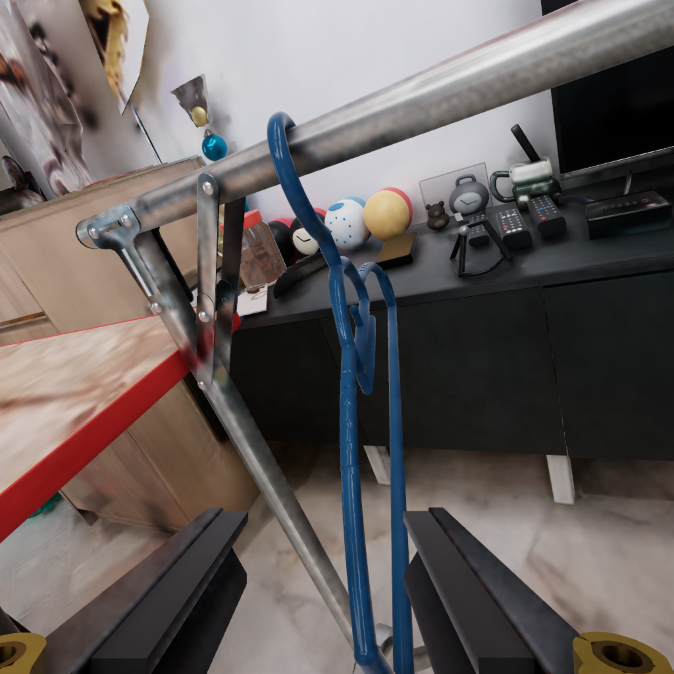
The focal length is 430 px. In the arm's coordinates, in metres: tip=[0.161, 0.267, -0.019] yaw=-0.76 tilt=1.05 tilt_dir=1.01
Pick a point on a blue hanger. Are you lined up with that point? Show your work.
Blue hanger: at (357, 575)
Going straight down, the gripper lands at: (354, 599)
Gap right in the image ≈ 0.003 m
Gap up in the image ≈ 0.006 m
Image right, in the arm's axes = (cos(yaw), sin(yaw)) = (cos(-0.76), sin(-0.76)) = (0.725, -0.689)
Image up, in the arm's axes = (-sin(yaw), cos(yaw)) = (0.689, 0.725)
Move = gap right × image right + gap up × image up = 0.003 × (0.725, -0.689) + 0.006 × (0.689, 0.725) = (0.006, 0.002) m
Target = tip + move = (0.161, 0.267) + (0.006, 0.002) = (0.167, 0.269) m
Length of the move = √(0.006² + 0.002²) = 0.006 m
Lined up (within 0.02 m)? 0.006 < 0.02, so yes
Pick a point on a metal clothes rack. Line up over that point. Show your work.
Metal clothes rack: at (230, 185)
Going straight down, the gripper lands at: (354, 599)
Gap right in the image ≈ -0.022 m
Gap up in the image ≈ 0.152 m
Image right, in the arm's axes = (cos(yaw), sin(yaw)) = (cos(-0.76), sin(-0.76)) = (0.725, -0.689)
Image up, in the arm's axes = (-sin(yaw), cos(yaw)) = (0.689, 0.725)
Move = gap right × image right + gap up × image up = -0.022 × (0.725, -0.689) + 0.152 × (0.689, 0.725) = (0.089, 0.125) m
Target = tip + move = (0.161, 0.267) + (0.089, 0.125) = (0.250, 0.392) m
Length of the move = √(0.089² + 0.125²) = 0.153 m
Lined up already (within 0.02 m)? 0.153 ≥ 0.02, so no
